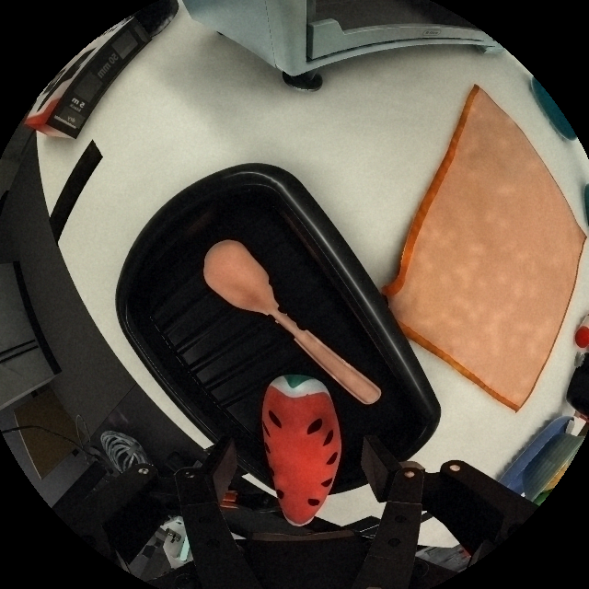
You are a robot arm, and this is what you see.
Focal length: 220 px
* **the pink spoon at pixel column 229, row 276 depth:** 12.9 cm
* **distance camera to the orange cloth at pixel column 455, row 275:** 13.4 cm
* **the point at column 366, row 421 / the watermelon toy at pixel column 294, row 436 distance:** 7.5 cm
